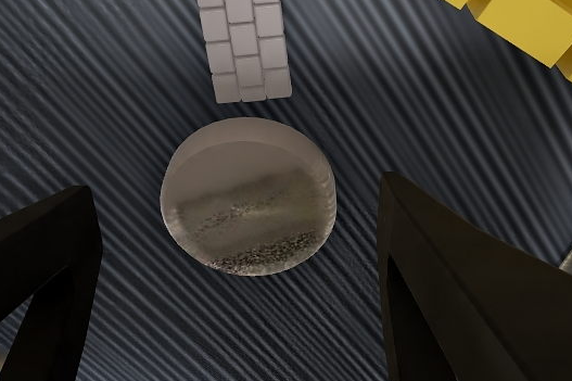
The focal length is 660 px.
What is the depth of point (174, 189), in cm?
11.7
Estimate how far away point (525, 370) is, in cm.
4.5
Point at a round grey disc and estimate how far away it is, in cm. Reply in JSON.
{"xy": [242, 191], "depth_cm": 11.7}
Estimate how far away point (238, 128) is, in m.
0.113
